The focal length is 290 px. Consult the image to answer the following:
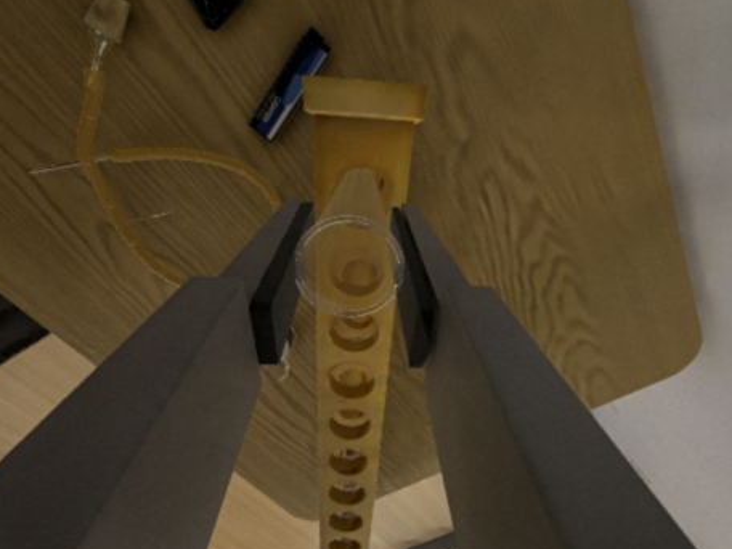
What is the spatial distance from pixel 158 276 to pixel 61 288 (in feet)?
0.321

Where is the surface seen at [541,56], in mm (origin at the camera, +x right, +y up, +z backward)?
(137, 169, -216)

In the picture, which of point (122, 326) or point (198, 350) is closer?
point (198, 350)

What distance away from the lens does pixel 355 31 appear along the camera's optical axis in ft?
0.689

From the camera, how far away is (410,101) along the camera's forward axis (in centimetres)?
10.4

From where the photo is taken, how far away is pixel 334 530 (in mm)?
245

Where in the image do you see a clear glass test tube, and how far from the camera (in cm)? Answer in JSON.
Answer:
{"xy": [333, 272], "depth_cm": 7.4}

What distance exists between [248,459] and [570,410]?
48.7 cm

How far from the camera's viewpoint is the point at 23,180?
0.839ft

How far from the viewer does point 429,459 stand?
1.361 ft

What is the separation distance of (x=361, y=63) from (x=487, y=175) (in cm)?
13.8

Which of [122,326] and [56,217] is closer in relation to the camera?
[56,217]

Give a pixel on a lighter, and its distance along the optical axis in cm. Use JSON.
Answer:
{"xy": [304, 63], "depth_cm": 20.9}

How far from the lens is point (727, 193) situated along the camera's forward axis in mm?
232

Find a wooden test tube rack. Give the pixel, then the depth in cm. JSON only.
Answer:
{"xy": [345, 366], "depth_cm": 26.9}

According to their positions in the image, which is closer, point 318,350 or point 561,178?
point 318,350

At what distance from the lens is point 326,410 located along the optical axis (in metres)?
0.189

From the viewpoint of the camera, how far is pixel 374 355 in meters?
0.169

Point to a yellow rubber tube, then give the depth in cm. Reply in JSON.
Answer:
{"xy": [82, 143], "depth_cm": 22.7}

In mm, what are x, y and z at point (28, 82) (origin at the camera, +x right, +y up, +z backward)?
(-257, 147, -225)

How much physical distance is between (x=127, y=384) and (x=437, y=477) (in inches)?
78.51
